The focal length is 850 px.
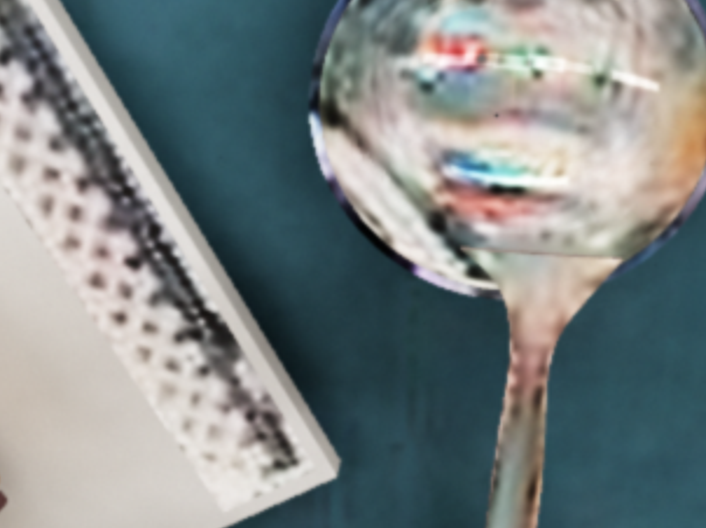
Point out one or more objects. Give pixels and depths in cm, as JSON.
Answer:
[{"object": "ladle", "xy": [618, 61], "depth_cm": 16.0}]

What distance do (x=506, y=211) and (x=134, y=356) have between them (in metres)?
0.087

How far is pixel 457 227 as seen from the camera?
15.7 cm

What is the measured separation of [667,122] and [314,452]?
103 millimetres

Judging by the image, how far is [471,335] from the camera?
18.9 cm

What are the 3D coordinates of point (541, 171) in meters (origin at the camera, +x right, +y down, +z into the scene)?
(0.038, -0.018, 0.168)

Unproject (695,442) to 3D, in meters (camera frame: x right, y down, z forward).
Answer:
(0.081, 0.042, 0.190)

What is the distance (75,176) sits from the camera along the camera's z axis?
18.1cm

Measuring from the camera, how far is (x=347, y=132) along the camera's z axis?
0.153 meters

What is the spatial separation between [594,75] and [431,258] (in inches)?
2.02

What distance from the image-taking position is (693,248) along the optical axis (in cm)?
17.9

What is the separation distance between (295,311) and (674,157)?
88 mm

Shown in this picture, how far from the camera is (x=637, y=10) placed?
15.1 cm

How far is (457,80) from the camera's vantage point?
17.4cm

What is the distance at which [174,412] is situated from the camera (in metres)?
0.192
